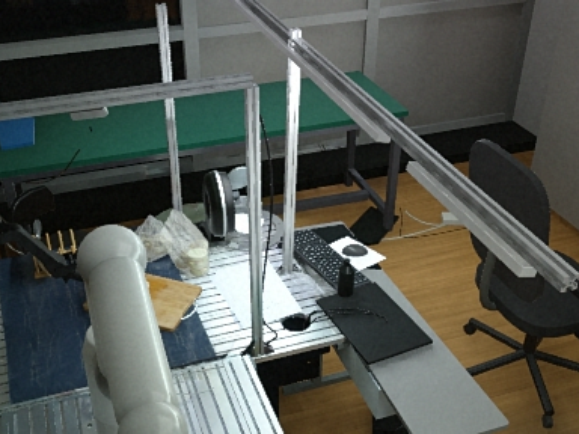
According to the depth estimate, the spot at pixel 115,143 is 11.2 feet from the camera.
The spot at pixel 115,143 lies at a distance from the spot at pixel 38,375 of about 5.1 feet.
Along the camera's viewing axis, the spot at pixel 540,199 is 7.8 feet out.
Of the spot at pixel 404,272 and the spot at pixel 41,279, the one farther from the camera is the spot at pixel 404,272.
